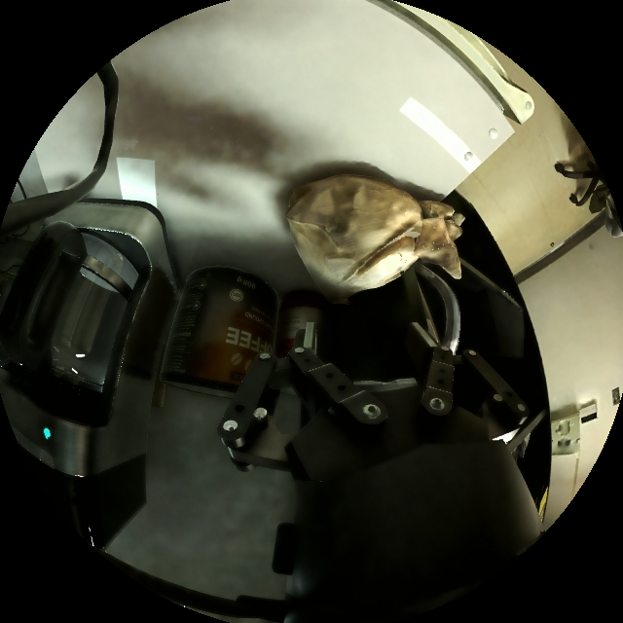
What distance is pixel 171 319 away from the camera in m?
0.401

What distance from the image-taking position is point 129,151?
118mm

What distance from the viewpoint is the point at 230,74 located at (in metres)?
0.082

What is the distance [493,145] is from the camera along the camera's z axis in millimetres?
107

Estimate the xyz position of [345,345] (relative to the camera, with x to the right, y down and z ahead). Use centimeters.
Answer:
(5.1, 5.1, 33.1)

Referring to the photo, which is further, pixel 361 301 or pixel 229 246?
pixel 361 301

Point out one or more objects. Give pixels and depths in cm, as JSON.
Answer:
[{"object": "crumpled bag", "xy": [360, 218], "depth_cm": 15.2}, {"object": "coffee canister", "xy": [225, 348], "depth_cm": 23.9}]

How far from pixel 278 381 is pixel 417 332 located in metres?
0.095

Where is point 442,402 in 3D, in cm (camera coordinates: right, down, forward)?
(4.8, 3.3, 6.6)

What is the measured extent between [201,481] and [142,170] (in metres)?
0.482

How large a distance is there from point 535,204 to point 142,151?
1841 mm

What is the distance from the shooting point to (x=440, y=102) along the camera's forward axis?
0.299 feet

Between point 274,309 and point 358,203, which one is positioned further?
point 274,309

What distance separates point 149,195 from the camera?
0.169 metres

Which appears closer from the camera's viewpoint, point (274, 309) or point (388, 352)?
point (388, 352)

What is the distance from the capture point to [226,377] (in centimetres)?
22.7

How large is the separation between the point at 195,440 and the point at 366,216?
440 millimetres

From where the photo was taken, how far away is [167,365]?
0.225 meters
